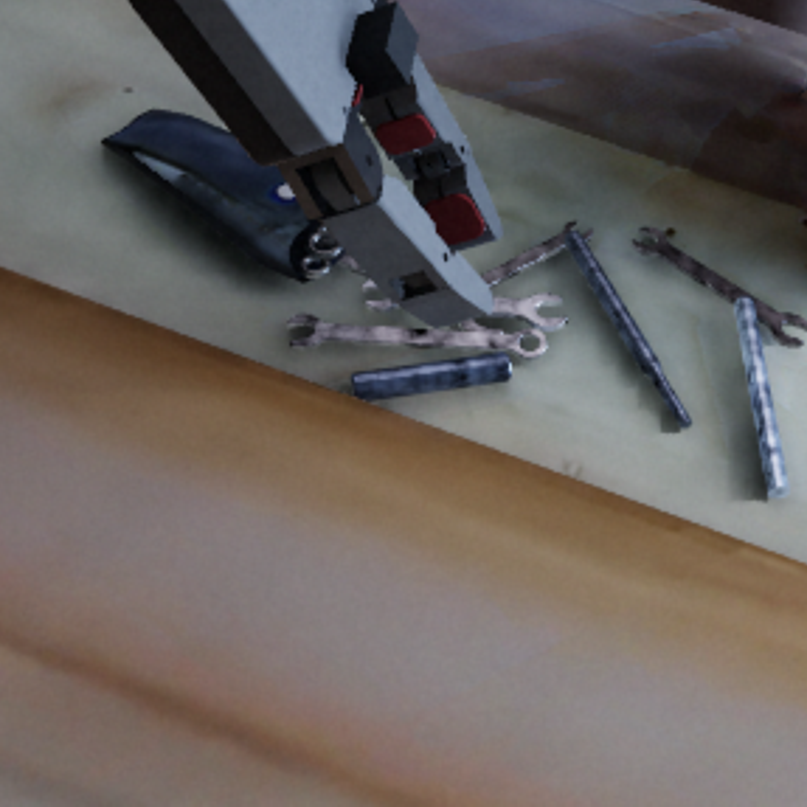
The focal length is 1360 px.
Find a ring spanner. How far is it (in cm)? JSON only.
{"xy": [375, 338], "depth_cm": 79.1}
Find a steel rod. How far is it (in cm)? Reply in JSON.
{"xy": [636, 338], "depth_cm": 80.6}
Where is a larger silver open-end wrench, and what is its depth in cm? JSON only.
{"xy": [549, 324], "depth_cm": 80.3}
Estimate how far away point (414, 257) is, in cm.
69.6
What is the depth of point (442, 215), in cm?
78.2
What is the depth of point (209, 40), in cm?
58.1
